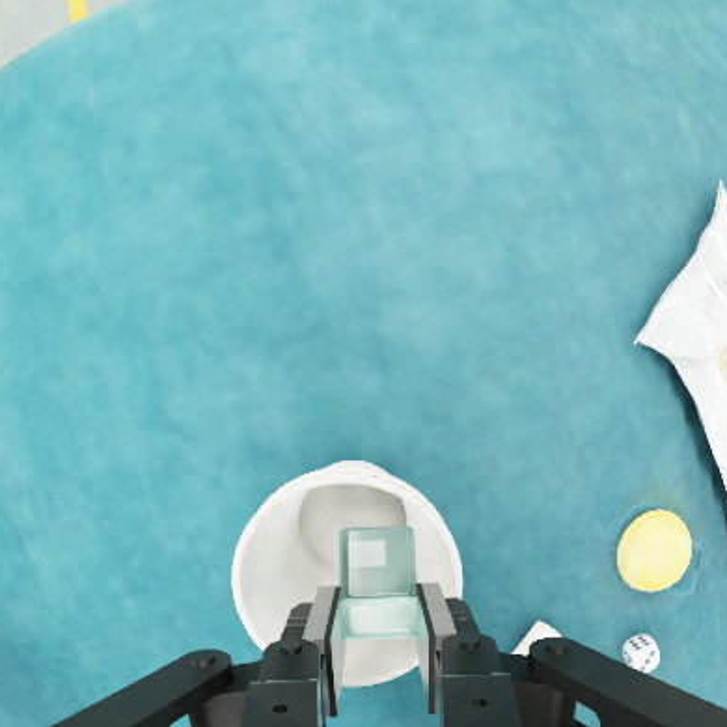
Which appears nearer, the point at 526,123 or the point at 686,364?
the point at 686,364

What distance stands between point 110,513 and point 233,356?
10.9cm

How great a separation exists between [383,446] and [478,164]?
0.501 ft

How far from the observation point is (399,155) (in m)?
0.264

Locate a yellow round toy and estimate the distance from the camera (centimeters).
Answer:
[666, 558], 23.6 centimeters

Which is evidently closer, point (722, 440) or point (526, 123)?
point (722, 440)

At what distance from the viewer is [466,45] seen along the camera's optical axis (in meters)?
0.266

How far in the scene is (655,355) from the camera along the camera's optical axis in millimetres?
260

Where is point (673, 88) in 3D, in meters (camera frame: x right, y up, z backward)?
(0.184, 0.178, -0.265)

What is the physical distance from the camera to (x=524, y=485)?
259 millimetres

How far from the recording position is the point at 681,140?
0.264 m

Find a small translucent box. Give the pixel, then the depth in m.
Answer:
(373, 601), 0.135 m

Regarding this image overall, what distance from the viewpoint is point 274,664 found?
9.5 cm

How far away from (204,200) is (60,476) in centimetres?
16.7

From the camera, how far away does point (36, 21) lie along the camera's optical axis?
101.1cm

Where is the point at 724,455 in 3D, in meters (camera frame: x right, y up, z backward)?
(0.191, -0.041, -0.237)

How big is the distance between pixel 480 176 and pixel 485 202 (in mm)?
15

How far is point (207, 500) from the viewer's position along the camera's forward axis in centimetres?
25.9
